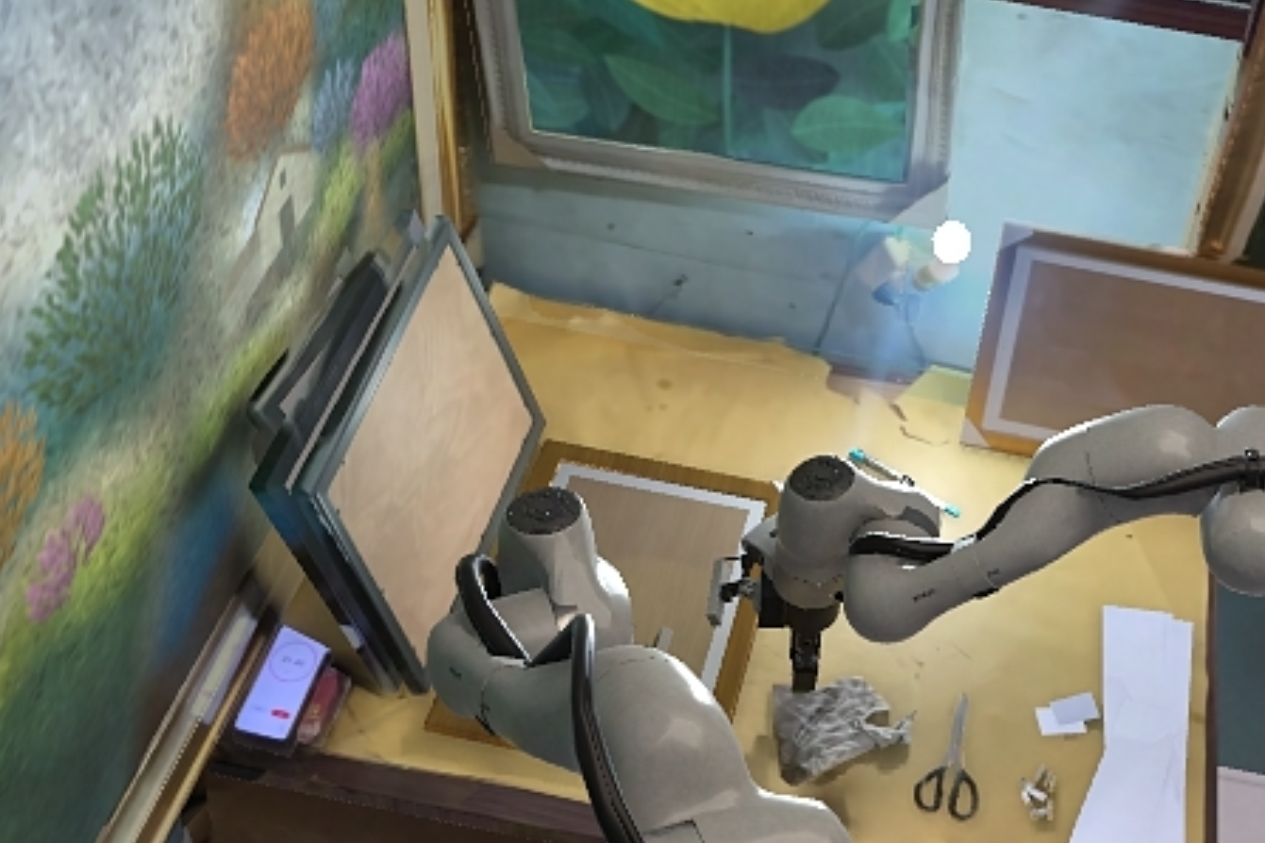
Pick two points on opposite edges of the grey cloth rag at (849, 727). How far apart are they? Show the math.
Physical span ≈ 17.2 cm
Edges: (772, 736), (913, 720)
Span in the image = √((913 - 772)² + (736 - 720)²) = 142 px
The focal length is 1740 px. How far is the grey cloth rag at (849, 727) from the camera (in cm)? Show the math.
Depth = focal length · physical span / span in the image = 1740 · 17.2 / 142 = 210.8 cm
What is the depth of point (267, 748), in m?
2.004
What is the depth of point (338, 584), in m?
1.959
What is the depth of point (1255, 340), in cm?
231.5
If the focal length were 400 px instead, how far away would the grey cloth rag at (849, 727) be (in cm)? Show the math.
Depth = focal length · physical span / span in the image = 400 · 17.2 / 142 = 48.5 cm
